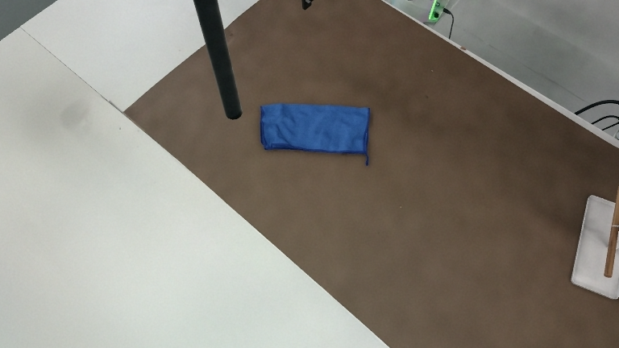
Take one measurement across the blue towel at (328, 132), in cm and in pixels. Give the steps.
Actual size ≈ 28.8 cm
Endpoints: (260, 127), (368, 136)
Size in the image = sqrt((368 - 260)^2 + (136 - 127)^2) = 108 px
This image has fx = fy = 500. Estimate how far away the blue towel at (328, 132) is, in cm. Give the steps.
Depth = focal length * actual size / size in the image = 500 * 28.8 / 108 = 133.3 cm
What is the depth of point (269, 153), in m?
1.31
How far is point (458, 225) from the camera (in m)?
1.22
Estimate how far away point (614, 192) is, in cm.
125.3
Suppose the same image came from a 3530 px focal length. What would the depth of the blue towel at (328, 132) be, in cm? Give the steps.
Depth = focal length * actual size / size in the image = 3530 * 28.8 / 108 = 941.3 cm
